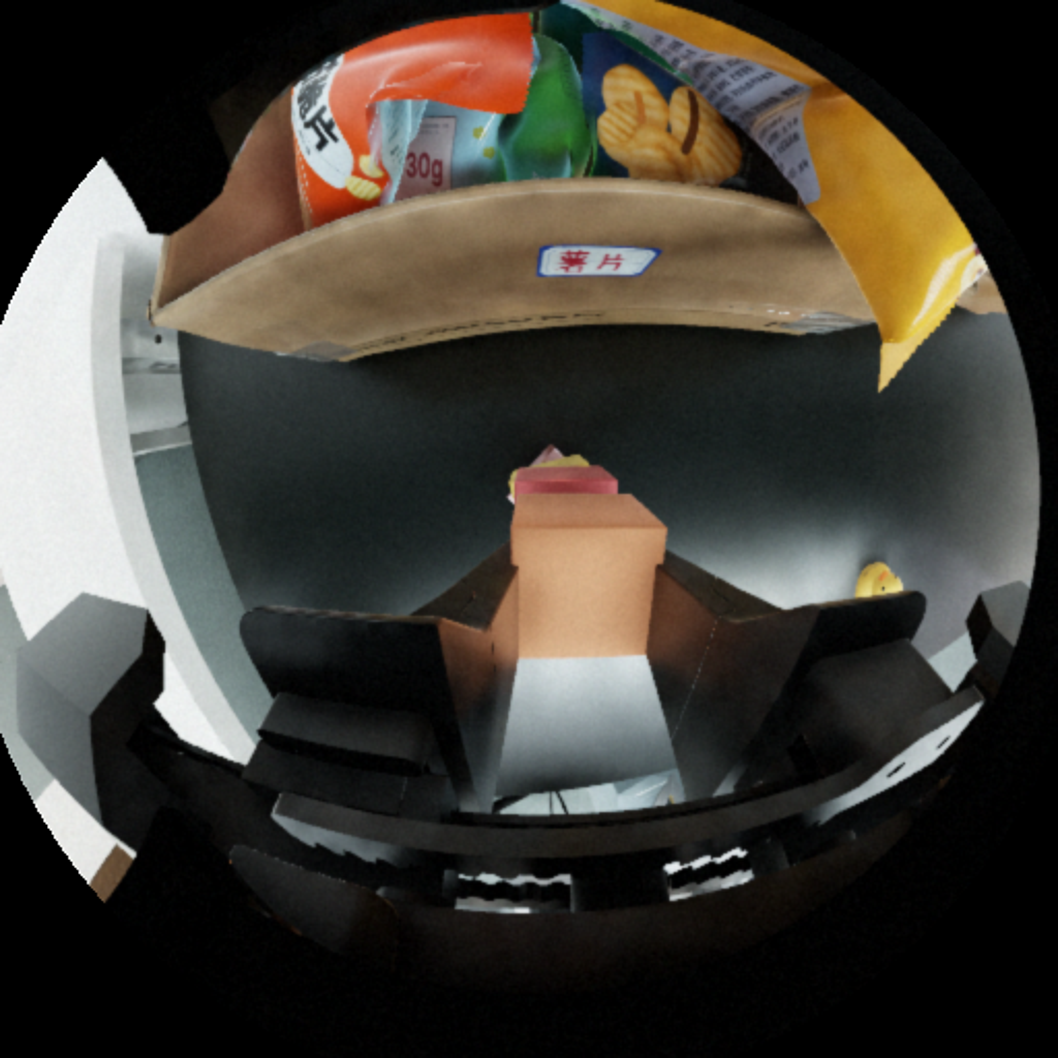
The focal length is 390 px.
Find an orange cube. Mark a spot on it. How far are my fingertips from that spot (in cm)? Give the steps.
Where the fingertips would meet: at (571, 554), depth ≈ 11.3 cm
Orange cube: at (602, 556), depth ≈ 8.6 cm
Forward = object depth − fingertip depth = 8.6 − 11.3 = -2.7 cm
Right of the fingertips ≈ 0.4 cm
Down from the fingertips ≈ -0.1 cm
Straight-line distance = √(forward² + right² + down²) = √((-2.7)² + 0.4² + (-0.1)²) = 2.7 cm
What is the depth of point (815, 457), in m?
0.22
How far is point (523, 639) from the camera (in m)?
0.09
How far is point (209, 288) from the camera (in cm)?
6.7
